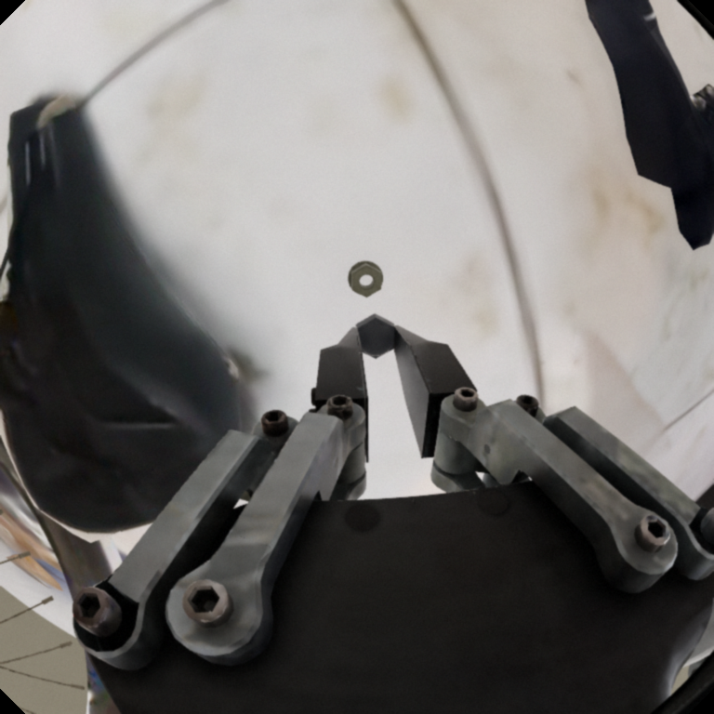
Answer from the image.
Measured from the camera, the hex nut located at (358, 272) is 6.0 in away.
Judging by eye, the dark hexagonal fastener located at (375, 336) is 4.8 in from the camera.
Depth comparison of the point at (446, 579) and the point at (385, 339): the farther is the point at (385, 339).
The distance from the hex nut located at (358, 272) to the dark hexagonal fastener located at (375, 336) is 1.8 in.
Taking depth into account, the point at (92, 186) and the point at (37, 437) are 5.0 in apart.
Relative to the camera, the point at (199, 386) sits at a depth of 6.0 in.
